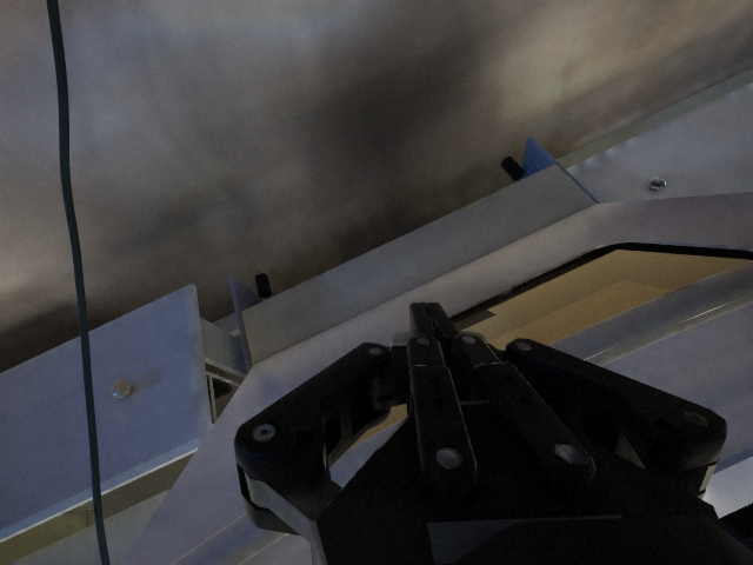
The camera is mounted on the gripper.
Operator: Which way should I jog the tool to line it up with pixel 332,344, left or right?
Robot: left
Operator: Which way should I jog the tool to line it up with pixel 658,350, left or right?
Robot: right
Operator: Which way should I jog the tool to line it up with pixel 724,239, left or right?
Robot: right
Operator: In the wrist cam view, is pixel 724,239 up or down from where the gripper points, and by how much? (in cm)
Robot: 0.3 cm up
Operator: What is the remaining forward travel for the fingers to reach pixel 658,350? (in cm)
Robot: 4.0 cm
